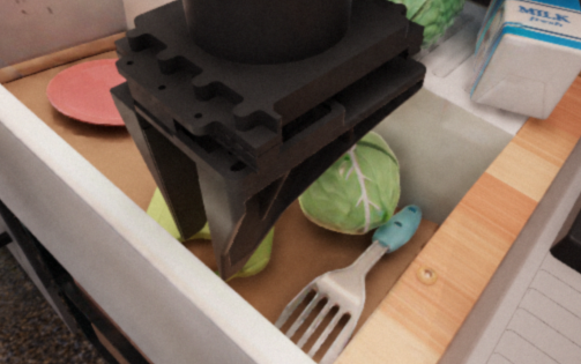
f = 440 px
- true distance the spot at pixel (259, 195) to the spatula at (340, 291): 0.073 m
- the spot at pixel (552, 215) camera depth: 0.166 m
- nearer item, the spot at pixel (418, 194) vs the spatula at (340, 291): the spatula at (340, 291)
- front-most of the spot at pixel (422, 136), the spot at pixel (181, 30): the spot at pixel (181, 30)
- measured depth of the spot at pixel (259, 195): 0.176 m
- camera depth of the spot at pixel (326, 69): 0.138 m
